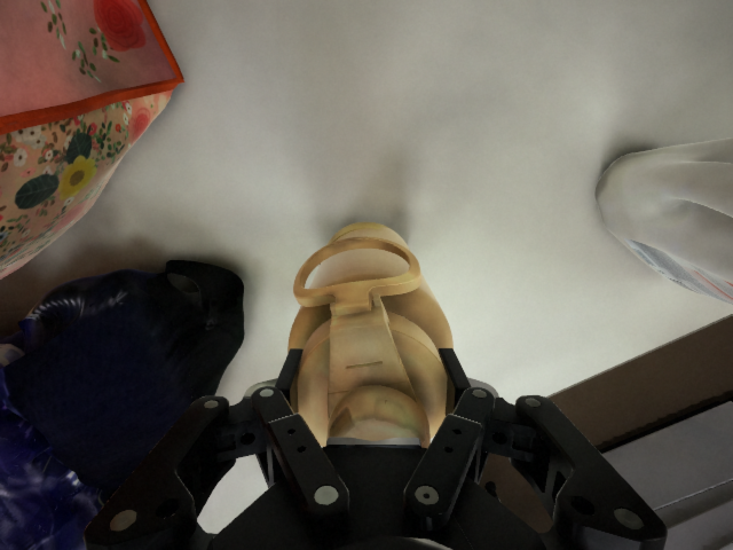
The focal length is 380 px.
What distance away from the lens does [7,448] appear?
0.33 m

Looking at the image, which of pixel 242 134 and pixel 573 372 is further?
pixel 573 372

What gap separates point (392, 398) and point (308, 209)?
28.5cm

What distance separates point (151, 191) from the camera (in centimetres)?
39.5

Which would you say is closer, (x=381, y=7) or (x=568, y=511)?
(x=568, y=511)

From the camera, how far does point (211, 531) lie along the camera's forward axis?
1.761 ft

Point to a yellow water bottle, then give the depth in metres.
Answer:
[395, 331], 0.162 metres

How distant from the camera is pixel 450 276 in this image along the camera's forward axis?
42.9cm

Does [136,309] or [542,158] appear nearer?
[136,309]

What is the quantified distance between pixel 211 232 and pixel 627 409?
183.2 centimetres

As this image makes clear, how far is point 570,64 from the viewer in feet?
1.20

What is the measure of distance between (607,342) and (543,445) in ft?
1.27

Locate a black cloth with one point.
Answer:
(209, 312)

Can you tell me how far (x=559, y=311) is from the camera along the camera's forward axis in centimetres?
44.4

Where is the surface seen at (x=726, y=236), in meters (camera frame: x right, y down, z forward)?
(0.266, -0.028, 0.283)

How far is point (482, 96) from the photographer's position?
14.70 inches

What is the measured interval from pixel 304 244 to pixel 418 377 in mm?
276

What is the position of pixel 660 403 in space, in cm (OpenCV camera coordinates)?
(122.2, 53.6, 159.4)

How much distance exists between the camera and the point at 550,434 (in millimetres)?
123
